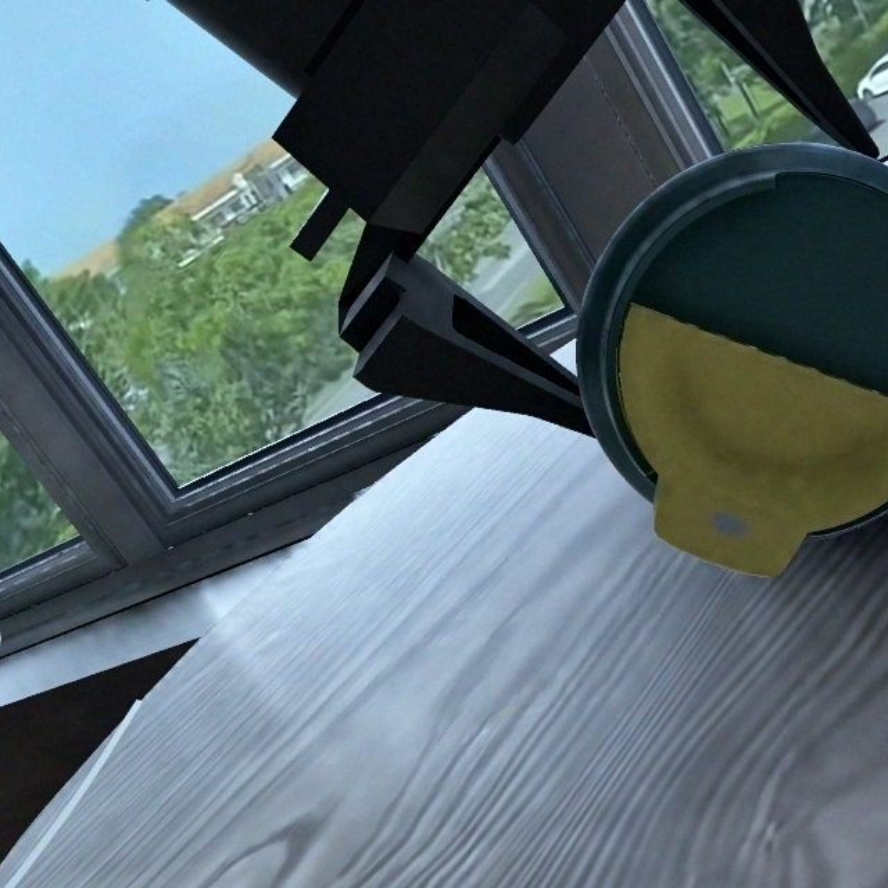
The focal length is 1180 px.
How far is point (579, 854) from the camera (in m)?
0.219
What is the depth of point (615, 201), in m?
0.693
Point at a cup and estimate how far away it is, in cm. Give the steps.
Location: (805, 380)
Opposite edges: (679, 172), (885, 514)
Size in pixels = sqrt((885 - 679)^2 + (514 - 172)^2) = 399 px
True size ≈ 8.2 cm
Distance from the camera = focal length * true size / size in pixels = 1180 * 8.2 / 399 = 24.3 cm
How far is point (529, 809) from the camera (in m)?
0.241
